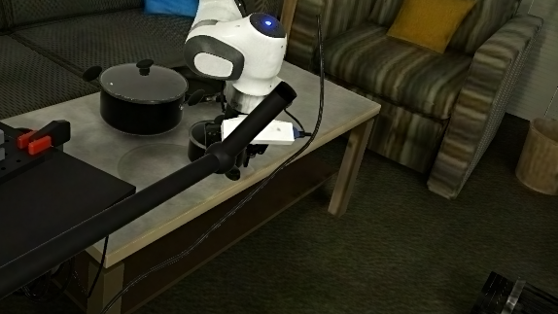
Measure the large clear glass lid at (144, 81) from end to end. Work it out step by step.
True size ≈ 23.5 cm
Endpoints: (98, 81), (187, 81)
Apparent size = 187 − 98 = 89 px
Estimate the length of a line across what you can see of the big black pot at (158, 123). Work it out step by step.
True size ≈ 22.0 cm
Endpoints: (99, 111), (183, 112)
Apparent size = √((183 − 99)² + (112 − 111)²) = 84 px
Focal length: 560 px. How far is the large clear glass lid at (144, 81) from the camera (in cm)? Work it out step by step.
Distance = focal length × true size ÷ apparent size = 560 × 23.5 ÷ 89 = 147.9 cm
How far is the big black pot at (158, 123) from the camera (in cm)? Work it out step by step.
Distance = focal length × true size ÷ apparent size = 560 × 22.0 ÷ 84 = 146.7 cm
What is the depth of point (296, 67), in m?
2.040
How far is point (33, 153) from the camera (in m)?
0.780
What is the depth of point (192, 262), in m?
1.477
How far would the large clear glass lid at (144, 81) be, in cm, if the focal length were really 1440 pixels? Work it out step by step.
Distance = focal length × true size ÷ apparent size = 1440 × 23.5 ÷ 89 = 380.2 cm
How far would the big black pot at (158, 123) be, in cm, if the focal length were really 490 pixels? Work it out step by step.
Distance = focal length × true size ÷ apparent size = 490 × 22.0 ÷ 84 = 128.3 cm
